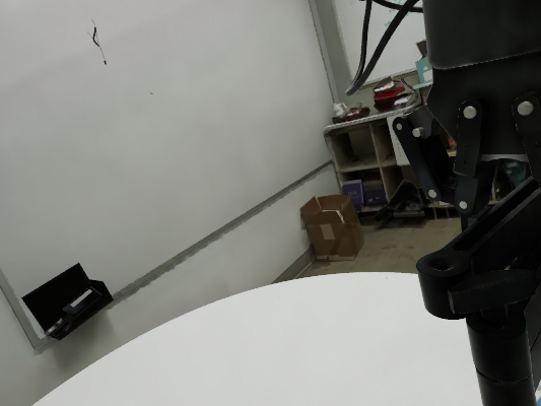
[request] Between point (203, 232) and point (7, 104), what's the distance, in feet?
[reply] About 2.9 ft.
[request] point (132, 290) or point (225, 198) nearer to camera
[reply] That's point (132, 290).
[request] Does point (7, 104) or point (203, 232) sit farther from the camera?
[reply] I think point (203, 232).
[request] Point (74, 281) vs point (109, 392): is the first one nearer the camera? (yes/no)
[reply] No.
[request] How long would a straight line from point (109, 392) to point (225, 198) be, in feet?
[reply] 4.5 ft or so.
